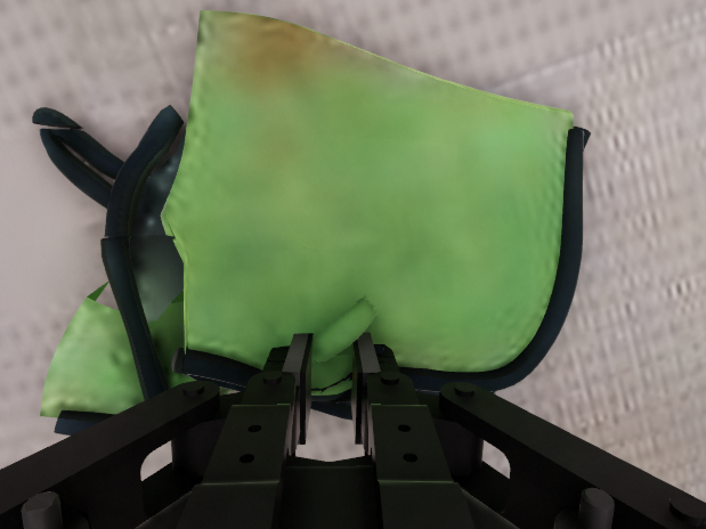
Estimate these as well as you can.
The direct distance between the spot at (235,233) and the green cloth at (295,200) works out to 2.3 centimetres.
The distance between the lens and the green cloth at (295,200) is 14.3 centimetres.
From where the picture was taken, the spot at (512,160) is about 15.3 centimetres away.
